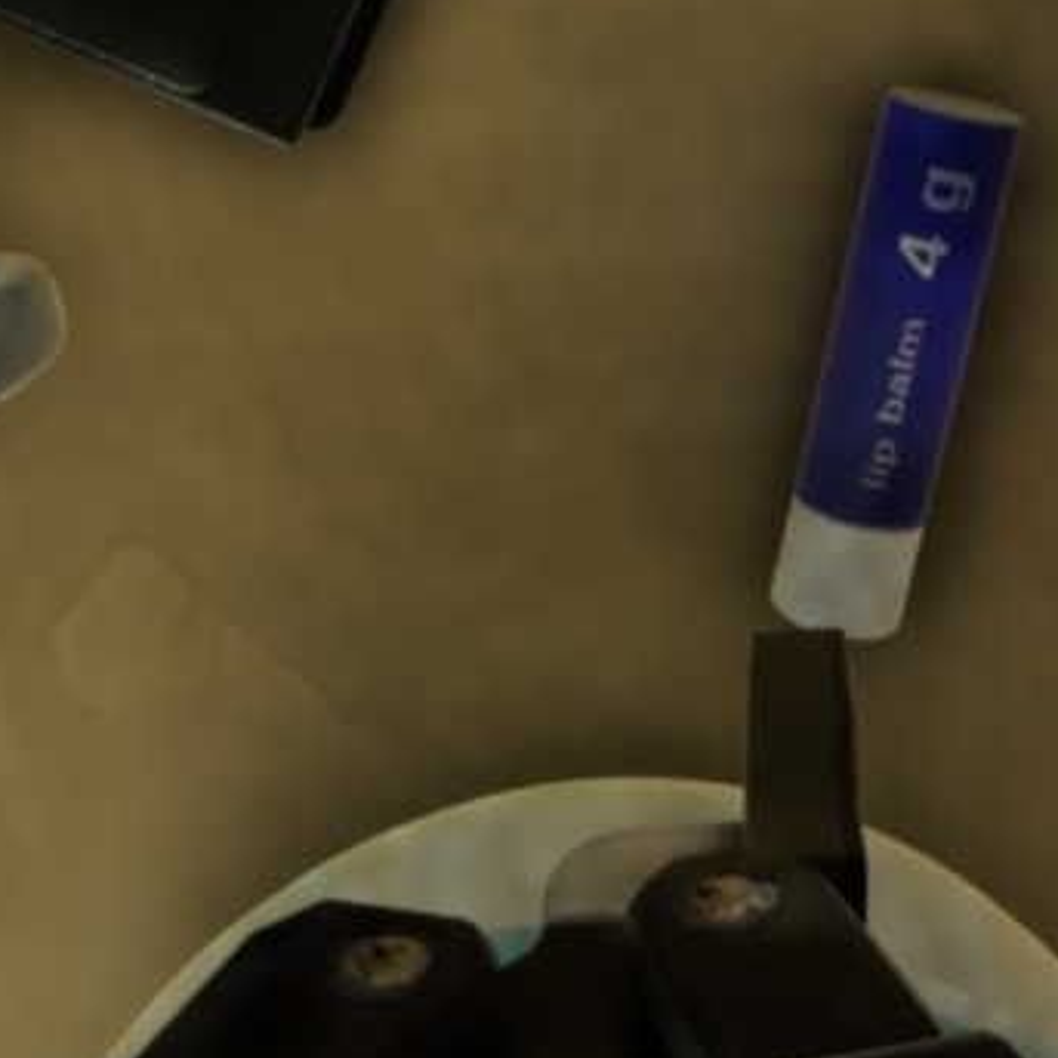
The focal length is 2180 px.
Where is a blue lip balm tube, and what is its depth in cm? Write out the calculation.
Position in the image: (960, 180)
Edges: (863, 483), (958, 95)
Apparent size = sqrt((958 - 863)**2 + (483 - 95)**2) = 399 px
True size ~ 4.8 cm
Depth = focal length * true size / apparent size = 2180 * 4.8 / 399 = 26.2 cm
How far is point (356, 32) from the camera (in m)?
0.263
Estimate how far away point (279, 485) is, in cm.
28.0
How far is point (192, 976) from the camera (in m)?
0.248
